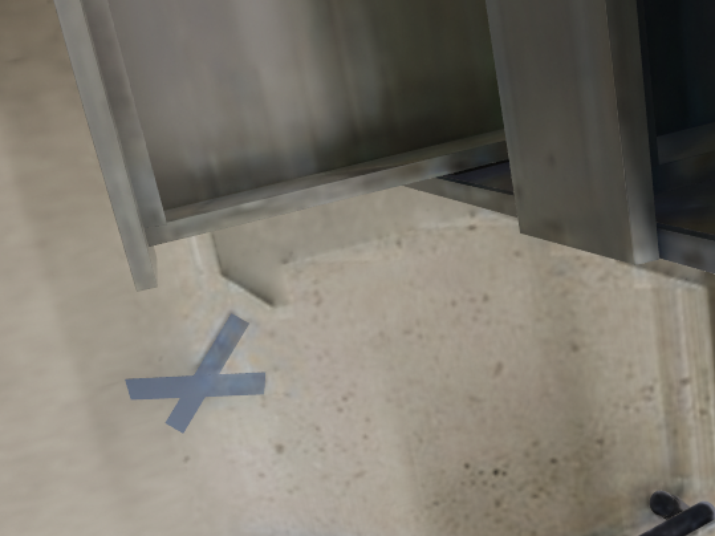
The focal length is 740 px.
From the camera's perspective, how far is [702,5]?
1.786 feet

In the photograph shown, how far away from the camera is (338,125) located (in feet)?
2.431

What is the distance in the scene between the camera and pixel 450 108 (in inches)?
30.32

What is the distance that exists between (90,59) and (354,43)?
0.897ft

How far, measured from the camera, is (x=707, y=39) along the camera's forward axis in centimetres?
55.1

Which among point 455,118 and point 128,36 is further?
point 455,118

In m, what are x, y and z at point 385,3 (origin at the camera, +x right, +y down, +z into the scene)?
(0.027, -0.262, 0.729)

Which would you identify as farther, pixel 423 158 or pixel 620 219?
pixel 423 158

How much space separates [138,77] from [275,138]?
14.0 cm

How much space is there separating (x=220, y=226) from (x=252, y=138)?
121 millimetres

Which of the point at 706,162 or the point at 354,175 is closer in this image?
the point at 706,162

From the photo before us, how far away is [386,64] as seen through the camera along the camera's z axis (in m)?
0.742

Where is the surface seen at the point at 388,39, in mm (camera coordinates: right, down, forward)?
(30, -229, 737)

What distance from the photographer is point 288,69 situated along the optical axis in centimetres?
71.6

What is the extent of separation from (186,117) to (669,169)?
0.435 meters

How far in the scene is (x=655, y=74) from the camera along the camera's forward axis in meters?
0.545

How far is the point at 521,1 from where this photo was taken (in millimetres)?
488
